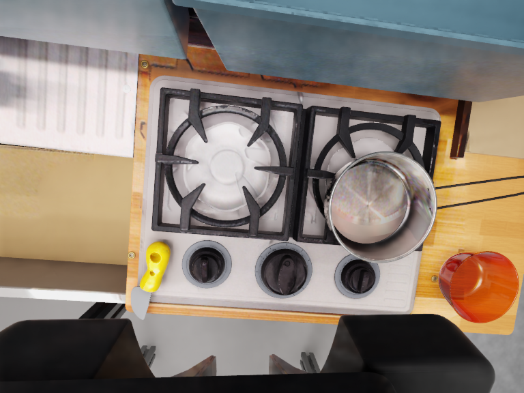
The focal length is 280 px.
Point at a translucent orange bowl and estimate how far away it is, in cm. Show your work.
Location: (472, 273)
Endpoints: (478, 251), (478, 323)
Size in the image = 323 - 251 = 72 px
Physical size ≈ 7.8 cm
Depth = focal length × physical size / size in the image = 280 × 7.8 / 72 = 30.3 cm
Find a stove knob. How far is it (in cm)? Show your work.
Location: (357, 272)
Endpoints: (346, 289), (370, 264)
Size in the image = √((370 - 346)² + (289 - 264)²) = 35 px
Physical size ≈ 3.7 cm
Depth = focal length × physical size / size in the image = 280 × 3.7 / 35 = 29.6 cm
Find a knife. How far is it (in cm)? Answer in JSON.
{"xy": [159, 267], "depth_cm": 27.2}
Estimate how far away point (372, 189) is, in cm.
27.5
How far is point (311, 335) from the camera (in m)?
0.884
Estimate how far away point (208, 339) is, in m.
0.859
